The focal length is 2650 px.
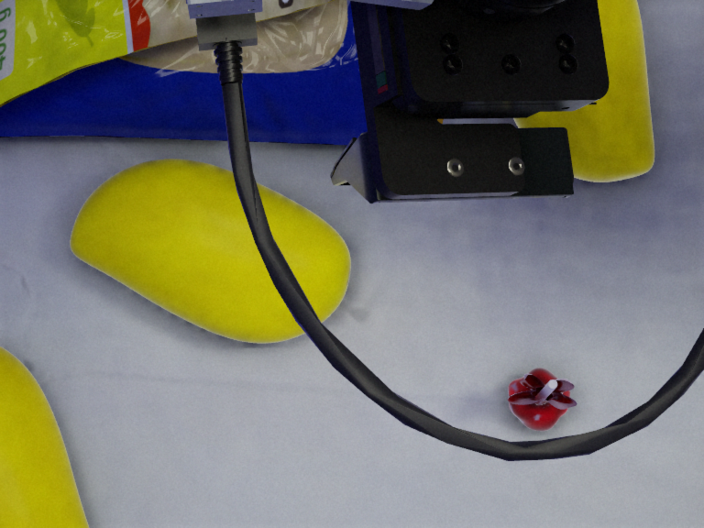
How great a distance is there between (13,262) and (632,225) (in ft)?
0.86

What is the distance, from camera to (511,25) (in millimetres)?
743

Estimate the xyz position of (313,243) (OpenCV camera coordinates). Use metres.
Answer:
(-0.016, -0.008, 1.076)

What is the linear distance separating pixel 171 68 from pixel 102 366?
0.13 m

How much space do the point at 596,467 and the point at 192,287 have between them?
18.8 centimetres

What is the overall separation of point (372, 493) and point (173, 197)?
0.15 meters

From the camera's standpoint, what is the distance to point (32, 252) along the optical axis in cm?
112.2

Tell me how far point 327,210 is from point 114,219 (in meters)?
0.10

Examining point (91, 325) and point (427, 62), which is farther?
point (91, 325)

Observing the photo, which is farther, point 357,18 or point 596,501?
point 596,501

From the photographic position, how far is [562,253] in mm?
1125

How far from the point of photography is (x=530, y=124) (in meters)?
1.09

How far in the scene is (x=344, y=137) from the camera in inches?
43.92

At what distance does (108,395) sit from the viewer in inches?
43.83

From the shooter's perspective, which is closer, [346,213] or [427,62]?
[427,62]

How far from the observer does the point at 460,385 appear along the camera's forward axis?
1.12 metres

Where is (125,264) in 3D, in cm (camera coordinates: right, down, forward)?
(-9.3, 0.0, 108.2)

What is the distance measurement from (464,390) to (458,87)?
1.308 ft

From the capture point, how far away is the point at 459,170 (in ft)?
2.46

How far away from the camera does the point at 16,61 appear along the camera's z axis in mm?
1045

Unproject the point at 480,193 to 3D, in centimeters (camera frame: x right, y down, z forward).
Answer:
(3.7, -2.0, 75.3)
